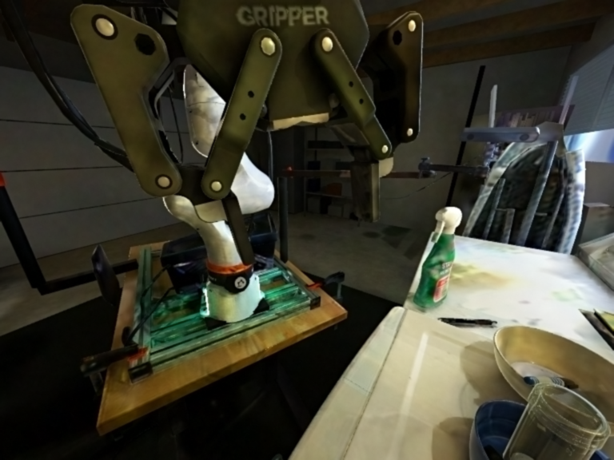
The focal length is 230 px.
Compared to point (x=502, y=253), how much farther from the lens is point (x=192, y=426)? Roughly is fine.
9 inches

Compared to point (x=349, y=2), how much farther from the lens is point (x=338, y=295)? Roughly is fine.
30 inches

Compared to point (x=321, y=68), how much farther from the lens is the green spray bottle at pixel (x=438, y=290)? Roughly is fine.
19 inches

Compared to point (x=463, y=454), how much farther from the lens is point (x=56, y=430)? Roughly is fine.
35 inches

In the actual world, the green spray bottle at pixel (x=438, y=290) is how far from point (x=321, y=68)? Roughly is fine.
25 inches

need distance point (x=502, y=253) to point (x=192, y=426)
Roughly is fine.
65 inches

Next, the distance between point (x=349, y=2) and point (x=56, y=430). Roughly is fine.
78 inches

